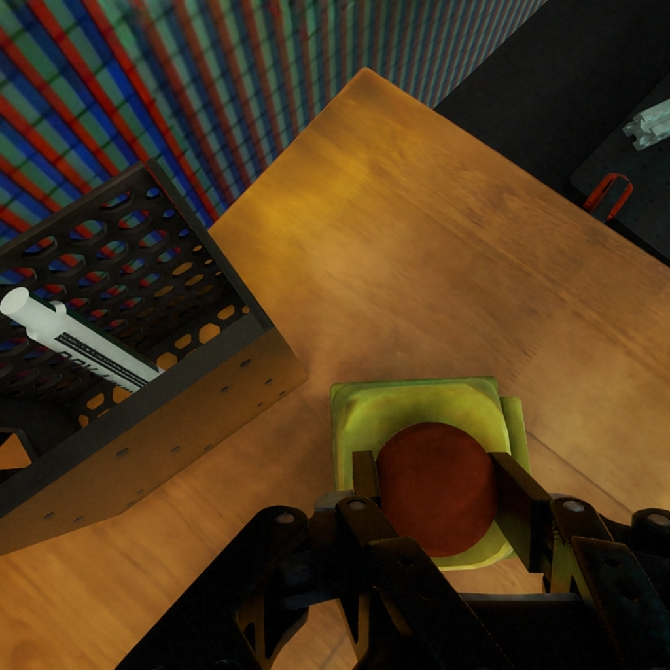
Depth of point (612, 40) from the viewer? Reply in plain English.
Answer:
Point (612, 40) sits 18.4in from the camera.
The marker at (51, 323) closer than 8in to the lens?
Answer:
yep
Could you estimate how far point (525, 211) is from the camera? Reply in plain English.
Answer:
Measured from the camera, point (525, 211) is 11.6in away.
